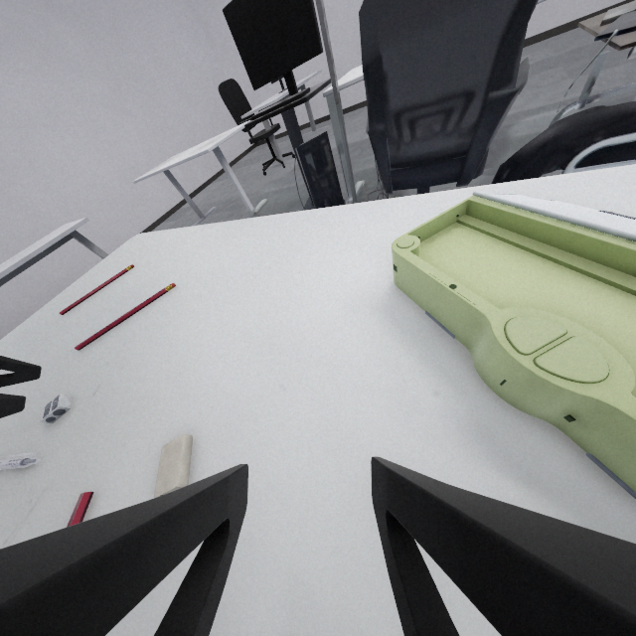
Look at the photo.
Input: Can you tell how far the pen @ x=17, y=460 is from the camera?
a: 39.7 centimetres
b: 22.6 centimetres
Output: b: 22.6 centimetres
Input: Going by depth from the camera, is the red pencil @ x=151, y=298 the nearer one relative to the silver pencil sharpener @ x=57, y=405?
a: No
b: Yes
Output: a: No
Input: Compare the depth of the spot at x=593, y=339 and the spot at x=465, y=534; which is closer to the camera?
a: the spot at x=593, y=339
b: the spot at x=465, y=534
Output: b: the spot at x=465, y=534
